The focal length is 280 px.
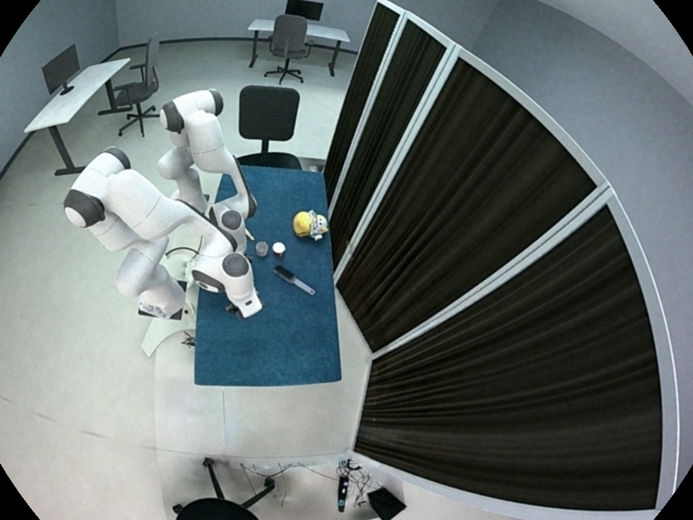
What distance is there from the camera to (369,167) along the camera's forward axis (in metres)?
1.361

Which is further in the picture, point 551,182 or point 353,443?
point 353,443

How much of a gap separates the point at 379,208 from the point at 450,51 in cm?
75.4

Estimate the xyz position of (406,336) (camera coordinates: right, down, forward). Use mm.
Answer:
(305, 391, 1357)

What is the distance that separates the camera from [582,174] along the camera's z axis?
47.8 centimetres

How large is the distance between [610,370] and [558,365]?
143mm

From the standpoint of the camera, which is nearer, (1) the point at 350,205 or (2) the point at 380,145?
(2) the point at 380,145

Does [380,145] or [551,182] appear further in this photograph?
[380,145]

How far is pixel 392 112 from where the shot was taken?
1.095 m

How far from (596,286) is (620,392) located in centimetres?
23.3

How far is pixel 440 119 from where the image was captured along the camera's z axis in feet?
2.623

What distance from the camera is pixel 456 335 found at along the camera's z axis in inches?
36.46

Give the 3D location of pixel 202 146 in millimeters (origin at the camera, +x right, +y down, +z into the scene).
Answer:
(-427, -335, 697)

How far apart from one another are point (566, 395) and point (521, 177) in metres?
0.564

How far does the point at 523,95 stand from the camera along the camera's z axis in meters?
0.527

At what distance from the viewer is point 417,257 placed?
1.134m

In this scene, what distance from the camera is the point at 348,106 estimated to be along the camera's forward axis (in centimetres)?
168.0
